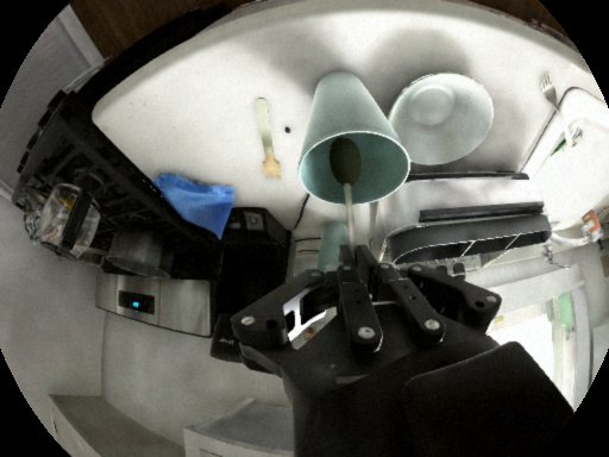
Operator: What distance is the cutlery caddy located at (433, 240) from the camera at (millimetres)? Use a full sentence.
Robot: The estimated depth of the cutlery caddy located at (433, 240) from the camera is 237 mm.
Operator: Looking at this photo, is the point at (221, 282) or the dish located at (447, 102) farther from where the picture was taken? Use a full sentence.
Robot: Of the point at (221, 282) and the dish located at (447, 102), the more distant from the viewpoint is the point at (221, 282).
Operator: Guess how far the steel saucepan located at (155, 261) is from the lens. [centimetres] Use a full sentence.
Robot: Measured from the camera, the steel saucepan located at (155, 261) is 45.0 cm away.
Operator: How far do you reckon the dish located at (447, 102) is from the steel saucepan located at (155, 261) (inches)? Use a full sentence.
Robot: The distance of the dish located at (447, 102) from the steel saucepan located at (155, 261) is about 24.8 in.
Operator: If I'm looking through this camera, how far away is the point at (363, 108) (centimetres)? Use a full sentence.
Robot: In camera coordinates, the point at (363, 108) has a depth of 14.8 cm.
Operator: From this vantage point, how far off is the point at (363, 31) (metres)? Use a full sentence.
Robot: The range from the camera to the point at (363, 31) is 0.156 m.
